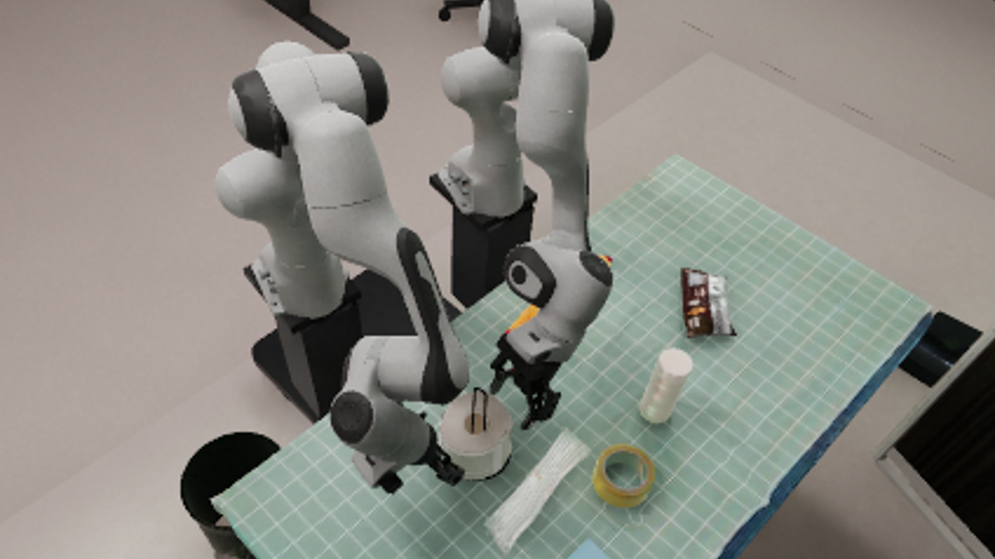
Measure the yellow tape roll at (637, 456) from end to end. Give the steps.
Actual size ≈ 11.0 cm
Endpoints: (610, 502), (636, 449)
Size in the image = √((636 - 610)² + (502 - 449)²) = 59 px
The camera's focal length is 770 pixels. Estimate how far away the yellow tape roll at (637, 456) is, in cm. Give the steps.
Distance from the camera = focal length × actual size / size in the image = 770 × 11.0 / 59 = 143.6 cm
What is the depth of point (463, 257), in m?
1.97
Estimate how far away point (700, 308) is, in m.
1.63
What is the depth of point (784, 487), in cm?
142.8
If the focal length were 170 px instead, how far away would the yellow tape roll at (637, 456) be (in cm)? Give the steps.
Distance from the camera = focal length × actual size / size in the image = 170 × 11.0 / 59 = 31.7 cm
